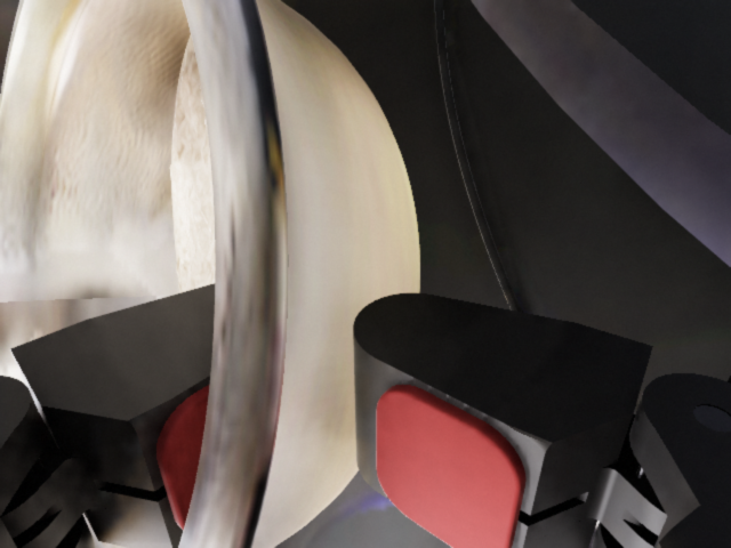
Looking through the camera, the surface at (x=316, y=96) is about one hundred twenty-four millimetres away.
Looking through the camera, the surface at (x=697, y=401) is about ninety-one millimetres away.
Looking through the camera, the surface at (x=455, y=396) is about ninety-four millimetres away.
Looking through the camera, the surface at (x=488, y=435) is about ninety millimetres away.
Looking through the camera, the surface at (x=203, y=254) is about two hundred eighteen millimetres away.
Looking through the camera, the surface at (x=75, y=128) is about two hundred thirty-six millimetres away.
